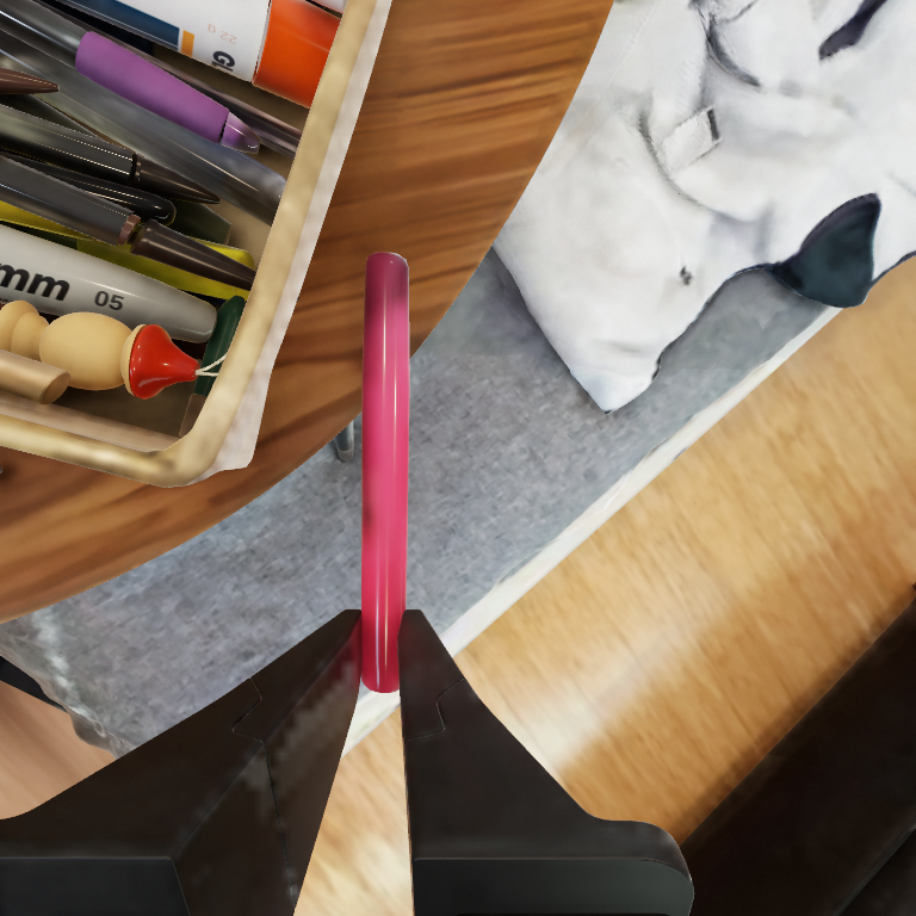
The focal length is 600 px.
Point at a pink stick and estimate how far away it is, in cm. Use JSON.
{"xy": [390, 309], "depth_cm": 12.7}
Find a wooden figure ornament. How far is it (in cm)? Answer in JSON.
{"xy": [148, 348], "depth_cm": 13.1}
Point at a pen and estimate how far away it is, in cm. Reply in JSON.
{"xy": [31, 30], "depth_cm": 14.1}
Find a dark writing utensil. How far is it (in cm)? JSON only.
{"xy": [79, 205], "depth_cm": 13.8}
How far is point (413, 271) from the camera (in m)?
0.21
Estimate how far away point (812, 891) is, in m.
1.03
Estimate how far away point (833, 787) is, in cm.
116.9
